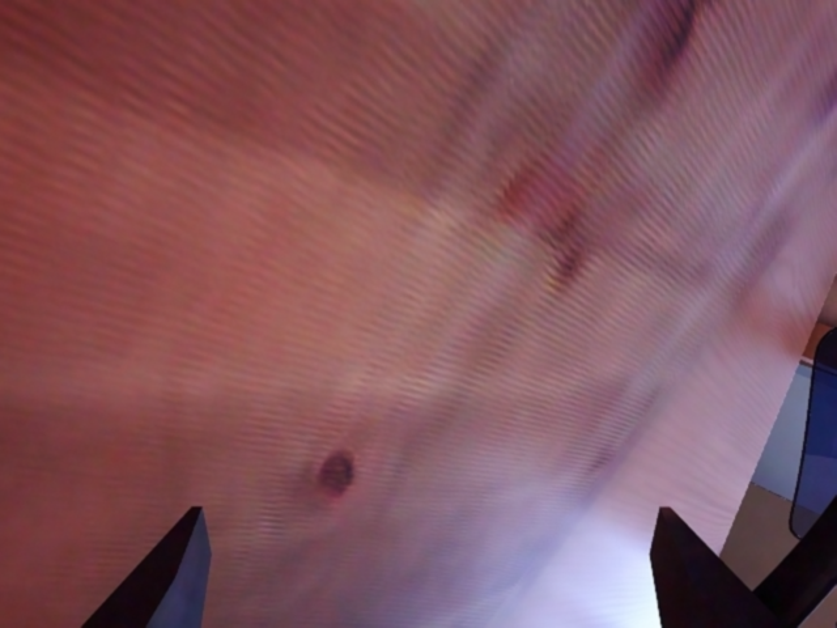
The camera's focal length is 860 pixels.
Prompt: gap between jaw tips and the point at x=324, y=148 (centimeters)? Roughly is fine. Just the number.
Response: 8

Prompt: Closer to the TCP: the point at x=114, y=419 or the point at x=467, y=368?
Response: point at x=114, y=419

